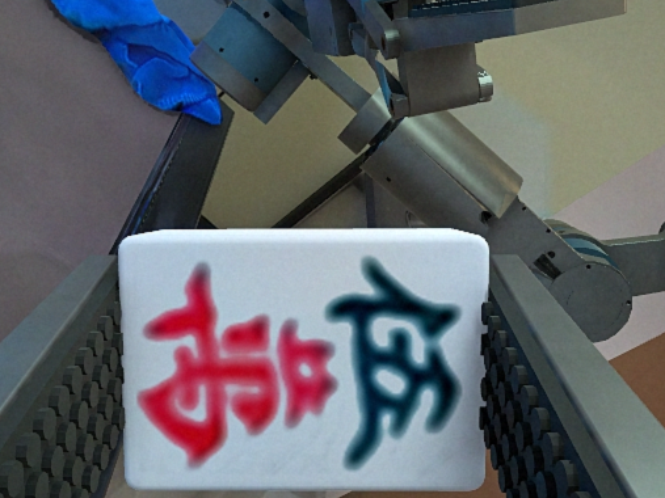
(1) I'd like the distance from the camera to the blue towel near [112, 5].
[A] 1.09m
[B] 2.26m
[C] 0.25m
[D] 0.53m
Solution: [D] 0.53m
(2) Please tell me the depth of the spot at pixel [569, 349] as seen from the camera.
[A] 0.05m
[B] 0.03m
[C] 0.07m
[D] 0.02m
Solution: [C] 0.07m
(3) Kindly provide the distance between the spot at pixel [398, 207] and the blue towel near [112, 5].
[A] 1.11m
[B] 0.51m
[C] 2.38m
[D] 5.12m
Solution: [A] 1.11m
